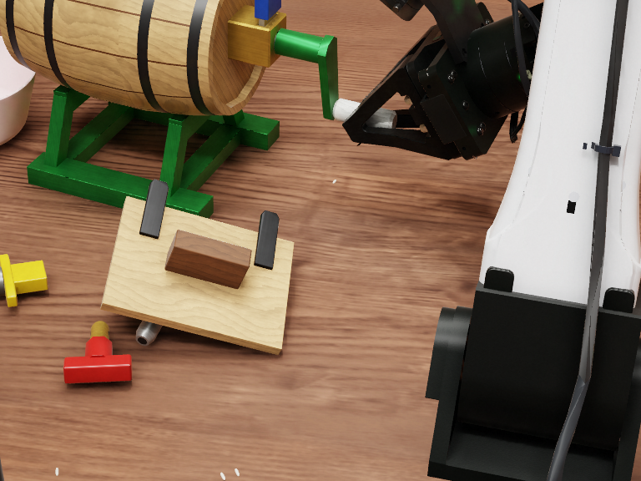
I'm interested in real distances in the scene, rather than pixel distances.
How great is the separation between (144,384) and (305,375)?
0.093 metres

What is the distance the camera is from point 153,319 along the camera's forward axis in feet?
2.560

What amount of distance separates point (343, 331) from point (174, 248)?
11.7 cm

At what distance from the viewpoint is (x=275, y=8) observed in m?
0.869

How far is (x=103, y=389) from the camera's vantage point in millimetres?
770

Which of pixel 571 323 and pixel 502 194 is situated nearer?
pixel 571 323

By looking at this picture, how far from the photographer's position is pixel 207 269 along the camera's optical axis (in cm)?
79.6

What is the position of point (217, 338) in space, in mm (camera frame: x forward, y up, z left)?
(790, -57, 60)

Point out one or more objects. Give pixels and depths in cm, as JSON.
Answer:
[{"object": "crank", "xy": [323, 47], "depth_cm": 86.0}, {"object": "hatch lid", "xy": [207, 283], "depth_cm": 80.4}, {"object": "yellow knob", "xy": [10, 275], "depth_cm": 82.9}]

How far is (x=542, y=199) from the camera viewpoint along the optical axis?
1.716 ft

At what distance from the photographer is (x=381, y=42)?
1.142 metres

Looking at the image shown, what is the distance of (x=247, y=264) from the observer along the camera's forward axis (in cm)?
79.1

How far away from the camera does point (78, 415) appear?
29.59 inches

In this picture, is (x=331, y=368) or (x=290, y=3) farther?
(x=290, y=3)

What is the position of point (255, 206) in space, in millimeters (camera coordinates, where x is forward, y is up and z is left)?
(929, 23, 45)

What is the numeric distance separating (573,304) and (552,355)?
2.2 centimetres

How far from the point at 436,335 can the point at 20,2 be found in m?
0.441

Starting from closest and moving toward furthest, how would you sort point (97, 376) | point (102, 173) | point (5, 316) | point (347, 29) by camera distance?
point (97, 376), point (5, 316), point (102, 173), point (347, 29)
